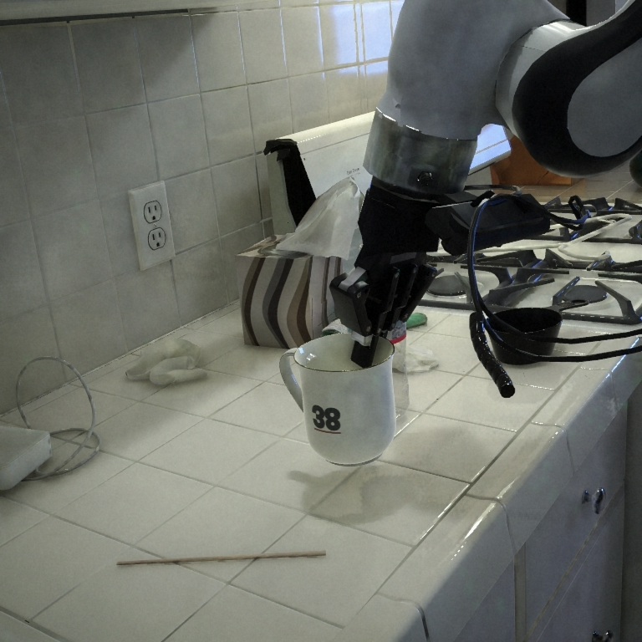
Straight-line distance, the white mug located at (x=354, y=413) to the pulled tissue located at (x=324, y=231)? Roughly is fine. -> 44 cm.
What's the z-distance of the burner grate located at (x=498, y=301) from the camera? Roughly is fine. -> 125 cm.
I'd like the distance from the camera to the wooden chopstick located at (x=136, y=562). Roughly is fine. -> 71 cm.
closer one? the white mug located at (x=354, y=413) / the spot at (x=269, y=206) -> The white mug located at (x=354, y=413).
Of the spot at (x=544, y=239) and the pulled tissue located at (x=324, y=231), which sits deeper in the scene? -> The spot at (x=544, y=239).
How far back from the lens is the spot at (x=486, y=203)? Roughly is fine. -> 63 cm.
